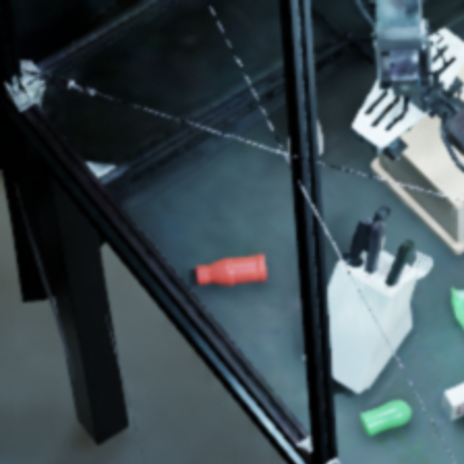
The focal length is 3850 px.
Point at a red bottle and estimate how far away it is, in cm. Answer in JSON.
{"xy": [220, 274], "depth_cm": 417.9}
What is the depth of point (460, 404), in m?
4.098
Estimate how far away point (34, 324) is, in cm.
504.2
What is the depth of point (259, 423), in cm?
412.5
